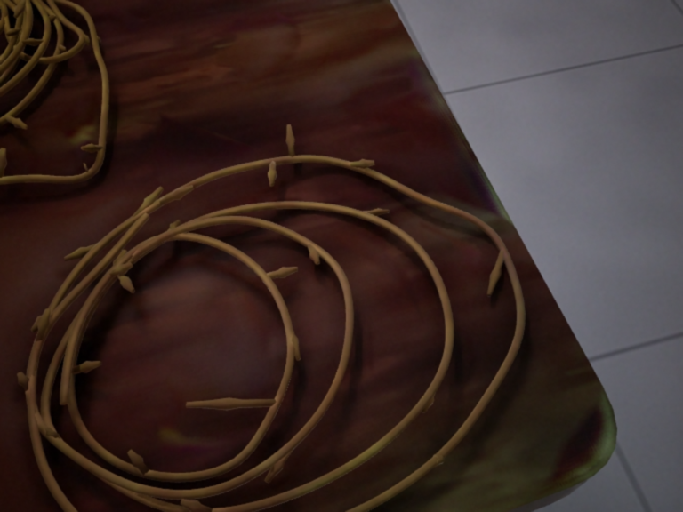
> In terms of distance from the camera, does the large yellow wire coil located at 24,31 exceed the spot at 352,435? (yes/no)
Yes.
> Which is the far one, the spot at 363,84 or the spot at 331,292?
The spot at 363,84.
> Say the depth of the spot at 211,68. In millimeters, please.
361 mm.
